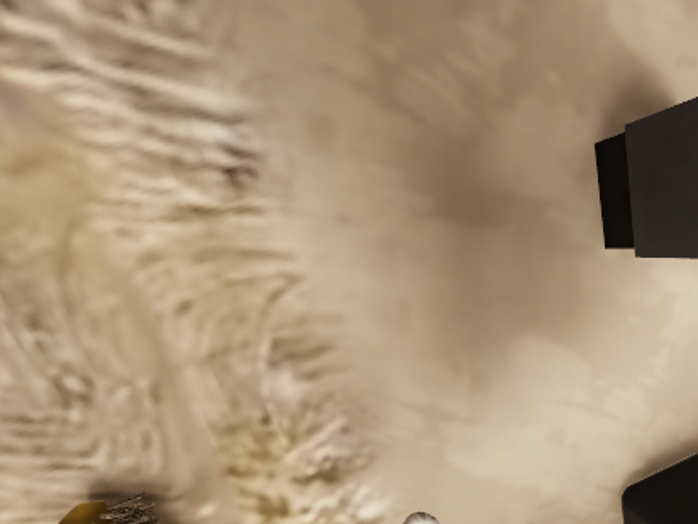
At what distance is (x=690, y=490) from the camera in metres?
0.105

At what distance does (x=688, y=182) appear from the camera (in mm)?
85

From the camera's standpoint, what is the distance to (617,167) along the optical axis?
10.7cm

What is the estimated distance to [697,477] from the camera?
110mm

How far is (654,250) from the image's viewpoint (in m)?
0.096

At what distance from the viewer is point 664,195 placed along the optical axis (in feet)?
0.299

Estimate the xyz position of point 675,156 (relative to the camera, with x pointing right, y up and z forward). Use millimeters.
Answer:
(93, 27, 88)

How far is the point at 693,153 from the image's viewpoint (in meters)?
0.083

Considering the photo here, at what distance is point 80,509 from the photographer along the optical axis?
3.64 inches

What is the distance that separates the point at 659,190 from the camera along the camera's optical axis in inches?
3.64
